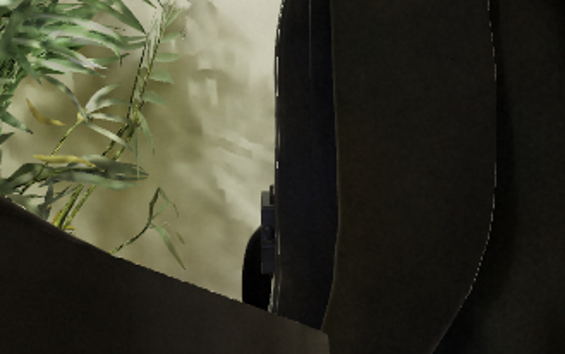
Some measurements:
The spot at pixel (165,47) appears at a camera distance of 0.500 metres.
Along the optical axis, the spot at pixel (208,76) is offset behind the spot at pixel (309,43) by 0.242 metres.
The direct distance between the spot at pixel (208,76) and the spot at pixel (399,258) works out to 0.320 metres.
Seen from the camera, the spot at pixel (492,330) lies at a depth of 0.287 metres.
The camera sees the spot at pixel (558,327) at a depth of 0.271 metres.
Relative to the camera, the spot at pixel (399,258) sits at a depth of 0.233 metres.
The z-distance from the camera to the spot at pixel (292,301) is 0.340 metres.
